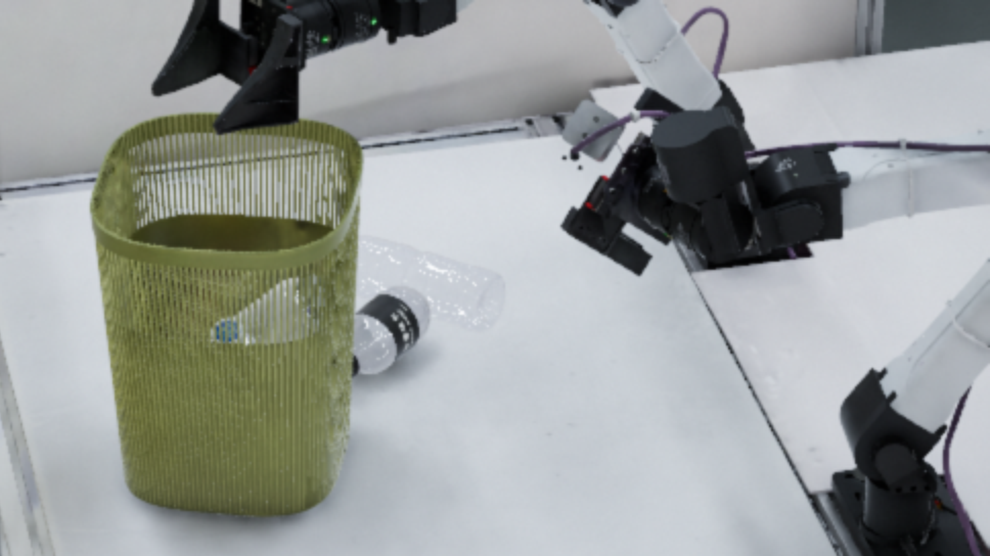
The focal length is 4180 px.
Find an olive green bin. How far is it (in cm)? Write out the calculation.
Pixel: (258, 413)
Edges: (209, 512), (229, 145)
Size in pixels = sqrt((229 - 209)^2 + (512 - 145)^2) = 368 px
True size: about 34.9 cm
Distance from the camera = focal length * true size / size in pixels = 4180 * 34.9 / 368 = 396.4 cm
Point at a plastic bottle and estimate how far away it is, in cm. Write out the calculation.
Pixel: (379, 348)
Edges: (364, 305), (405, 353)
Size in pixels = sqrt((405 - 364)^2 + (353 - 305)^2) = 63 px
True size: about 6.2 cm
Distance from the camera = focal length * true size / size in pixels = 4180 * 6.2 / 63 = 411.4 cm
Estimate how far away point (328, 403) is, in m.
3.84
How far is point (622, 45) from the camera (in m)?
4.11
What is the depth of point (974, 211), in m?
4.30
